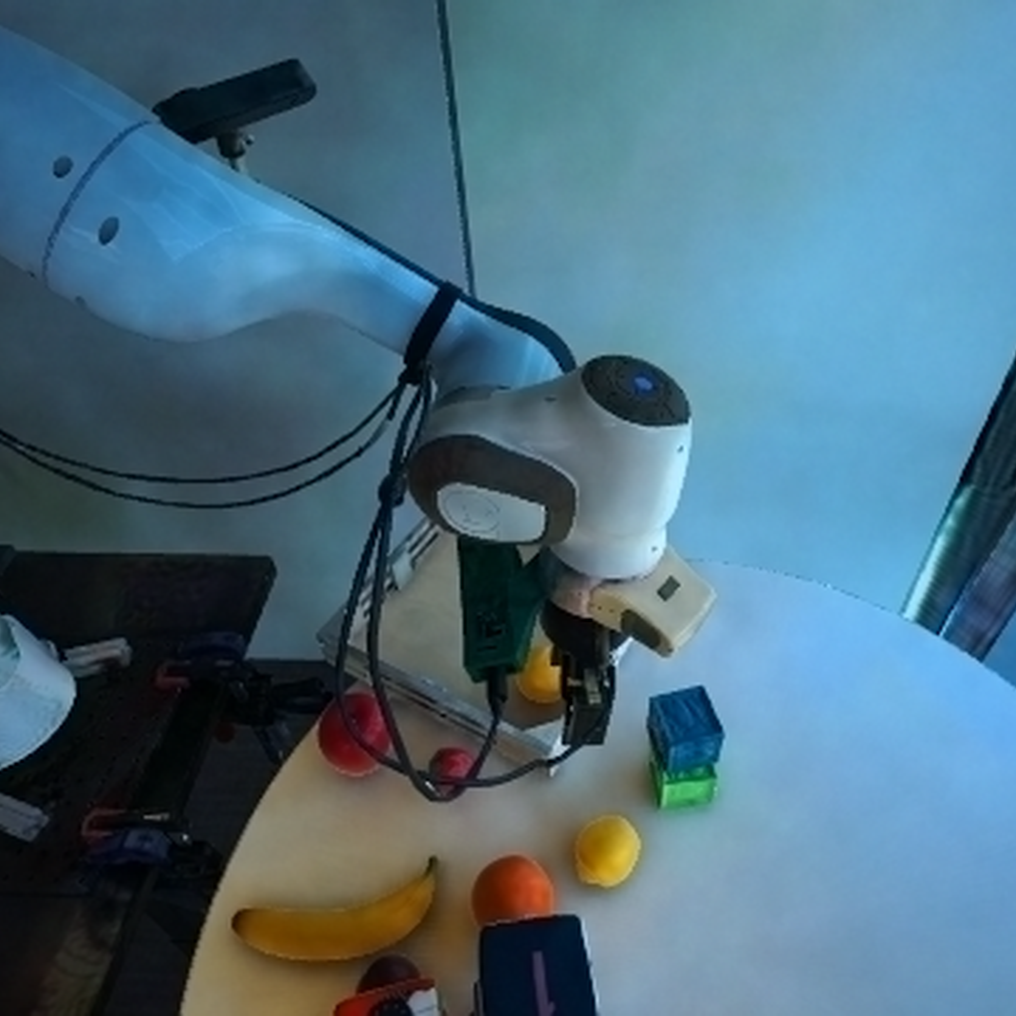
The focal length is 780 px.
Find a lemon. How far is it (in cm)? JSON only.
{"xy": [599, 862], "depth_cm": 69.8}
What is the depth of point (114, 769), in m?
0.84
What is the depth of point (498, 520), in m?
0.49
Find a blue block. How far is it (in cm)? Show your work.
Pixel: (695, 726)
Endpoints: (674, 691), (696, 767)
Span in the image = √((696 − 674)² + (767 − 691)²) = 79 px
True span ≈ 7.5 cm
Distance = focal length × true span ÷ span in the image = 780 × 7.5 ÷ 79 = 74.1 cm
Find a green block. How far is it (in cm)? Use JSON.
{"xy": [673, 794], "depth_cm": 76.2}
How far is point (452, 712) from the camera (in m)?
0.82
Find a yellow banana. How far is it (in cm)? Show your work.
Pixel: (379, 915)
Endpoints: (254, 945), (431, 896)
Span in the image = √((431 − 254)² + (945 − 896)²) = 184 px
True span ≈ 15.5 cm
Distance = focal length × true span ÷ span in the image = 780 × 15.5 ÷ 184 = 65.7 cm
